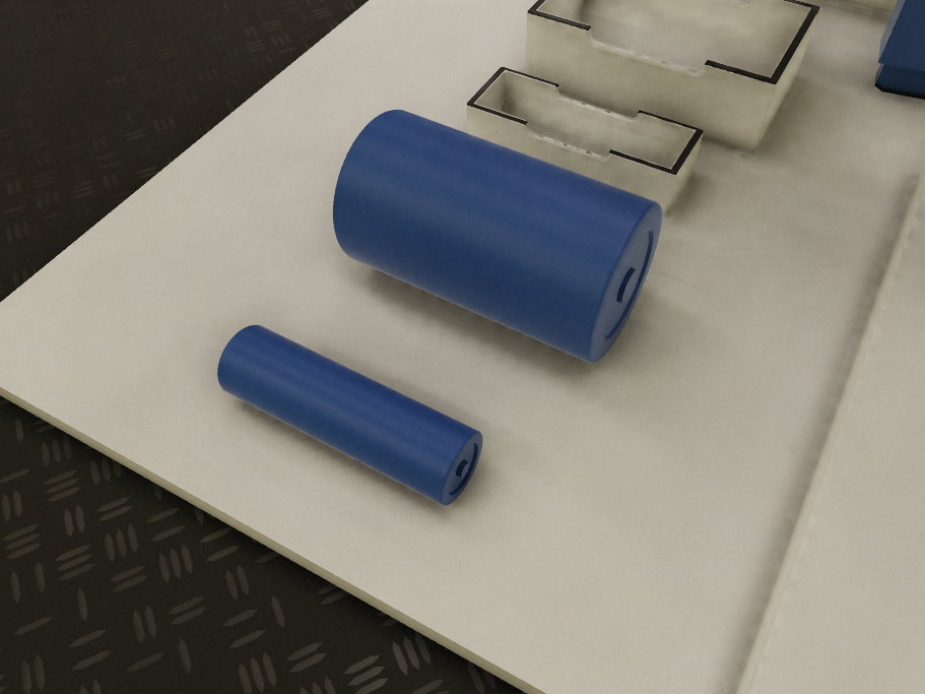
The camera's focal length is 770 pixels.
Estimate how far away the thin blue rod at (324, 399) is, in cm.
14.3
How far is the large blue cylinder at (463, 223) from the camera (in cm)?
14.8
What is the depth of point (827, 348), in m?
0.16
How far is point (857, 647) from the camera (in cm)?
11.1
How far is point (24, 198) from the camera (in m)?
0.20
